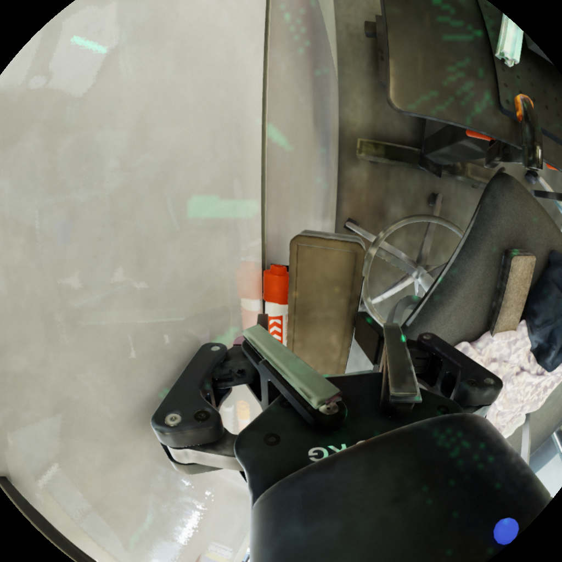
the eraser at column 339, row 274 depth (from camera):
15.6 cm
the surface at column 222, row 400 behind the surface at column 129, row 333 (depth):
3.8 cm
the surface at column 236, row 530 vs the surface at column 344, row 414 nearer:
the surface at column 344, row 414
